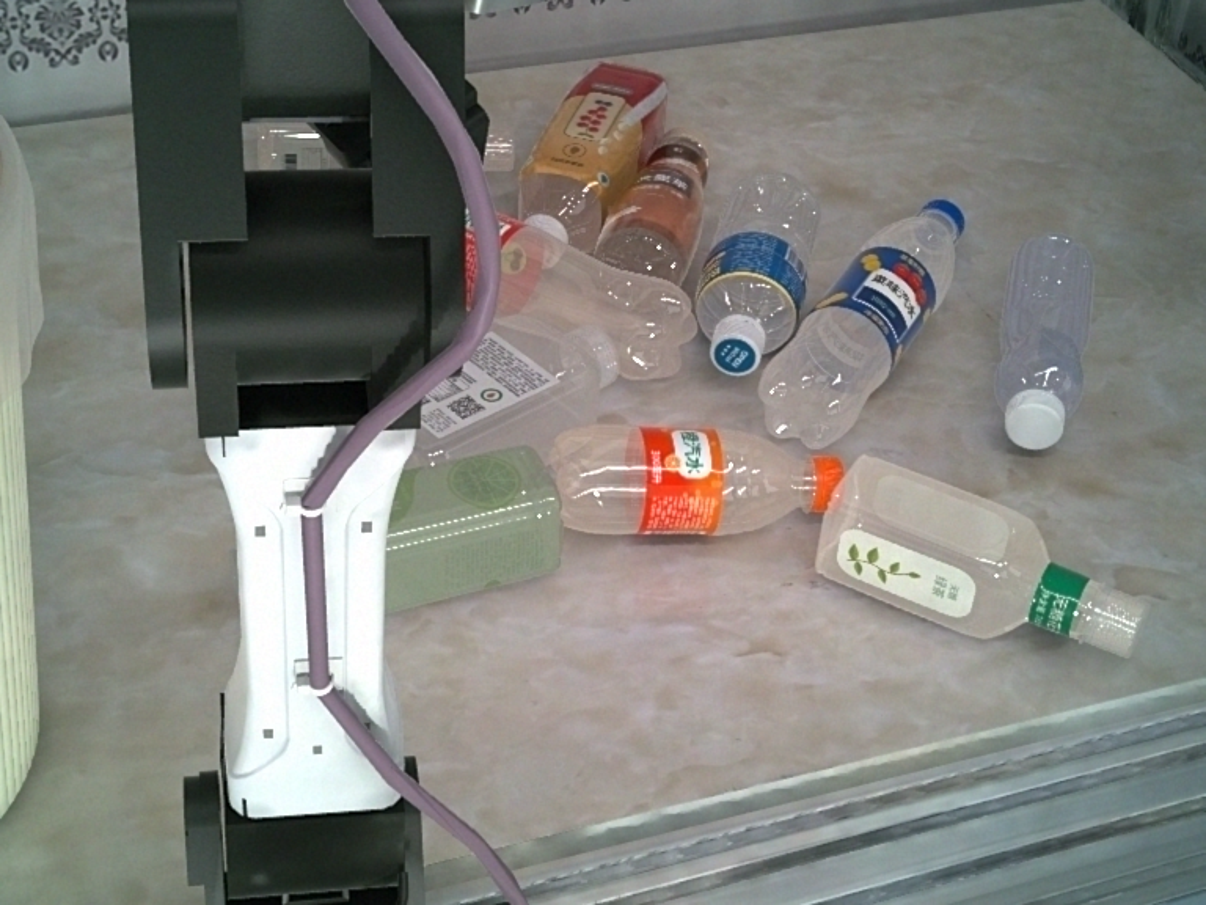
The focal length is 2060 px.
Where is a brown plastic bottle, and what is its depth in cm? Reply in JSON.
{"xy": [643, 219], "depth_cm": 124.0}
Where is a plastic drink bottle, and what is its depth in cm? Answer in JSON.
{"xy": [773, 225], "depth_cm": 124.3}
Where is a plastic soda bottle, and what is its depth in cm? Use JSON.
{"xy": [903, 294], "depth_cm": 121.0}
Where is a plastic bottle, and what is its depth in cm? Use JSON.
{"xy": [721, 501], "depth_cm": 107.6}
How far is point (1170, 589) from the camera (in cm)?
109.9
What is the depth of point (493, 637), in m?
1.038
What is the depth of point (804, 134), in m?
1.458
